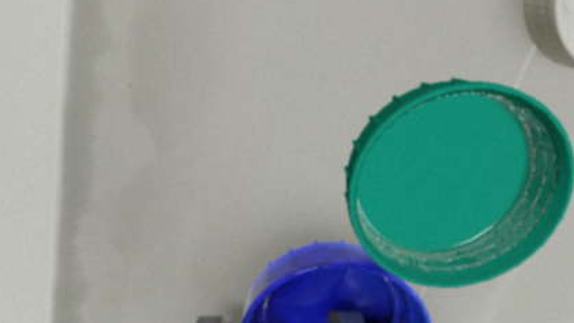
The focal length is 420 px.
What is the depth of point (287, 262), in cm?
8.8
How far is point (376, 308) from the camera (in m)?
0.10
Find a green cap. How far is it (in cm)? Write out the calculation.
Location: (477, 147)
Opposite edges: (346, 182), (573, 182)
Span in pixels = 573 - 346 = 227 px
True span ≈ 4.1 cm
Distance from the camera = focal length · true span / span in pixels = 420 · 4.1 / 227 = 7.6 cm
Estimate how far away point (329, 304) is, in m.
0.10
